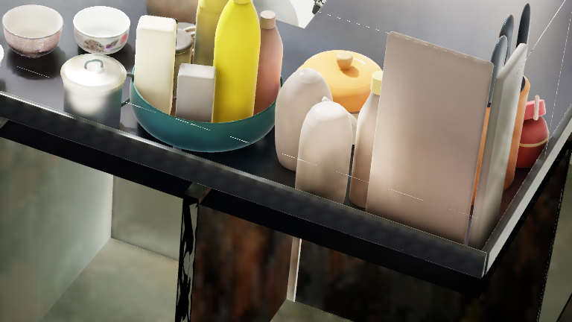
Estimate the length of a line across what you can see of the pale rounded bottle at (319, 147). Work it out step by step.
Actual size ≈ 8.8 cm
Opposite edges: (299, 144), (350, 153)
Size in pixels = √((350 − 299)² + (153 − 144)²) = 52 px
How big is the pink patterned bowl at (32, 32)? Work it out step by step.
Actual size ≈ 10.6 cm
Opposite edges: (3, 31), (61, 31)
Size in pixels = 61 − 3 = 58 px
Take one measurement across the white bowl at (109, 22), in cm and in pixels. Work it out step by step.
Actual size ≈ 10.3 cm
Opposite edges: (73, 27), (128, 33)
Size in pixels = √((128 − 73)² + (33 − 27)²) = 55 px
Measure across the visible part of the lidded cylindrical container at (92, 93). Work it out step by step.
Actual size ≈ 12.3 cm
Opposite edges: (84, 118), (105, 55)
Size in pixels = √((105 − 84)² + (118 − 55)²) = 66 px
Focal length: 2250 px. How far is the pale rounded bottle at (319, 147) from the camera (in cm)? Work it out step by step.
Distance from the camera = focal length × actual size / size in pixels = 2250 × 8.8 / 52 = 380.8 cm
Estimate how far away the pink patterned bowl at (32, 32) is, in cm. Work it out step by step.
Distance from the camera = focal length × actual size / size in pixels = 2250 × 10.6 / 58 = 411.2 cm
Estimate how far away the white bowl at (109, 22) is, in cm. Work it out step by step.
Distance from the camera = focal length × actual size / size in pixels = 2250 × 10.3 / 55 = 421.4 cm
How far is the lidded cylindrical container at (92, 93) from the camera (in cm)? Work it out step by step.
Distance from the camera = focal length × actual size / size in pixels = 2250 × 12.3 / 66 = 419.3 cm
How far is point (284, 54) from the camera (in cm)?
426.2
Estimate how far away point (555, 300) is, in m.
4.744
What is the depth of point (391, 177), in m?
3.768
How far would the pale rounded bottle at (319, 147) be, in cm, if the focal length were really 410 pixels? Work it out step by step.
Distance from the camera = focal length × actual size / size in pixels = 410 × 8.8 / 52 = 69.4 cm
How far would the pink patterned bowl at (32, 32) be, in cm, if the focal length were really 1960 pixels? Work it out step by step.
Distance from the camera = focal length × actual size / size in pixels = 1960 × 10.6 / 58 = 358.2 cm
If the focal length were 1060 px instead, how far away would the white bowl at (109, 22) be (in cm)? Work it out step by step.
Distance from the camera = focal length × actual size / size in pixels = 1060 × 10.3 / 55 = 198.5 cm
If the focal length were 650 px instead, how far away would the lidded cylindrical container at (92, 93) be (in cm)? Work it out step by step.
Distance from the camera = focal length × actual size / size in pixels = 650 × 12.3 / 66 = 121.1 cm
